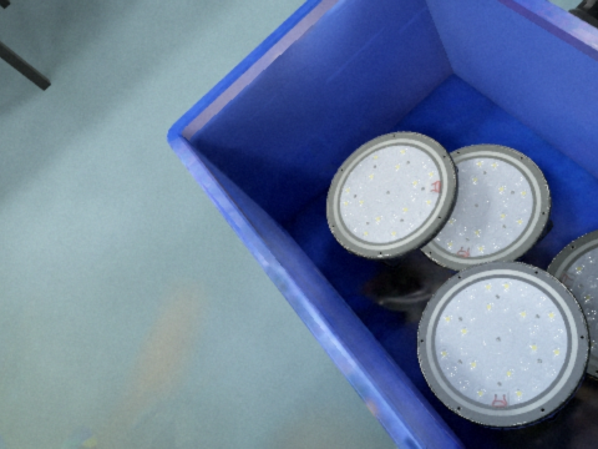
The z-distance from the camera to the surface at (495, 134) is 100.7 centimetres.
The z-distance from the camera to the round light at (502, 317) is 77.5 centimetres.
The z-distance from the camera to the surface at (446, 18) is 93.1 centimetres.
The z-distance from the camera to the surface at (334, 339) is 64.2 centimetres.
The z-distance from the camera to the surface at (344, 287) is 101.1 centimetres.
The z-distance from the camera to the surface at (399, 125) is 109.3 centimetres.
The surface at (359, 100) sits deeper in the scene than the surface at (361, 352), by 31.1 centimetres.
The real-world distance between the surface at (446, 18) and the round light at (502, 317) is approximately 43.6 centimetres.
